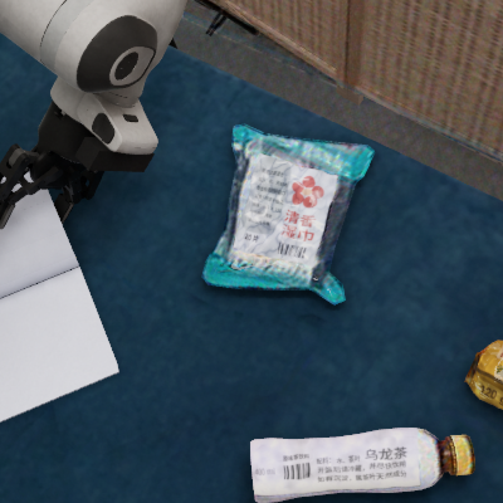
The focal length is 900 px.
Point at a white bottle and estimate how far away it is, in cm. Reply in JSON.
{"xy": [306, 458], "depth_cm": 89.8}
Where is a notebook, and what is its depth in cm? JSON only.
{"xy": [62, 351], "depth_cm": 104.5}
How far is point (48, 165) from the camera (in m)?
0.999
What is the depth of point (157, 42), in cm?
90.9
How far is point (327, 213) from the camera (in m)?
1.063
